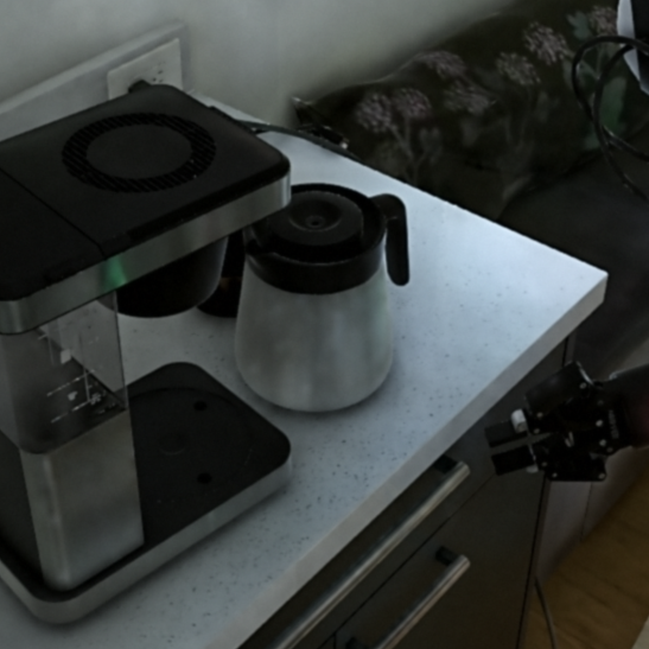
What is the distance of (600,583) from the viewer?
2.237m

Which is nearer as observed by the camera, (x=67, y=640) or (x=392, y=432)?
(x=67, y=640)

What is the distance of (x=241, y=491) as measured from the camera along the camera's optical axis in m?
1.098

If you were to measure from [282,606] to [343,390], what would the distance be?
0.205 m

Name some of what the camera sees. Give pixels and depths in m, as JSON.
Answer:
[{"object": "coffee maker", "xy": [45, 240], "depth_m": 0.853}]

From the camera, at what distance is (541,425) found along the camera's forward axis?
1.169 meters

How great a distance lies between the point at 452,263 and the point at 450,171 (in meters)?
0.638

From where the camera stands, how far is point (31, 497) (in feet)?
3.101

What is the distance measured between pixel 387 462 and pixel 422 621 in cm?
34.7

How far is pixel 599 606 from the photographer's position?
219.8 centimetres

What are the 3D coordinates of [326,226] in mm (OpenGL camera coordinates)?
(2, 90, -1164)

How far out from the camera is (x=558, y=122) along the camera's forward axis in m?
2.182

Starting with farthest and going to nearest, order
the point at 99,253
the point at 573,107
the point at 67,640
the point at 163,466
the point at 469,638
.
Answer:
1. the point at 573,107
2. the point at 469,638
3. the point at 163,466
4. the point at 67,640
5. the point at 99,253

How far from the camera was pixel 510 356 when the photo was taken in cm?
129.4

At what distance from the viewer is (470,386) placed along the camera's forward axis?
1259 mm

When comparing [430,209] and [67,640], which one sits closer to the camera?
[67,640]

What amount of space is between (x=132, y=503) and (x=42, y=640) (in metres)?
0.133

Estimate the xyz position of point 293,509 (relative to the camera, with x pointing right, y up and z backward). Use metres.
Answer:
(-0.027, -0.163, -1.131)
